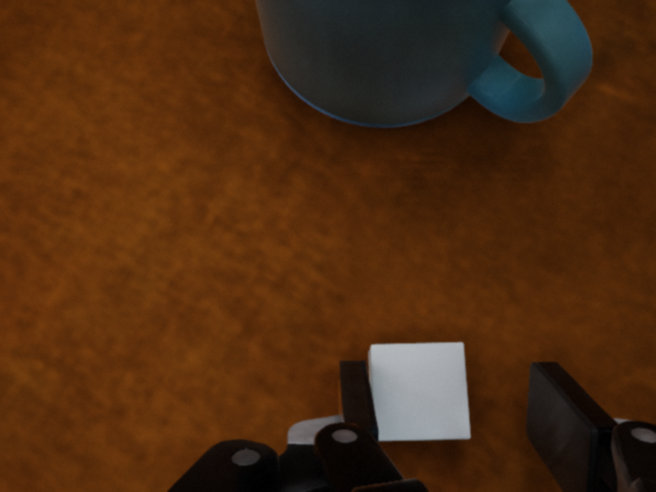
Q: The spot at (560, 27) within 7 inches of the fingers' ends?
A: Yes.
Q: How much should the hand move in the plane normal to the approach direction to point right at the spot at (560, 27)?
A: Right by 1.0 inches, then up by 3.7 inches.
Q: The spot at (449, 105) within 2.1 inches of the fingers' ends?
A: No.
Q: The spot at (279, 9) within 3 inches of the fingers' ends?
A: No.
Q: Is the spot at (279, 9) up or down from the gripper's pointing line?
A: Up.
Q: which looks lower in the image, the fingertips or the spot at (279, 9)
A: The fingertips.
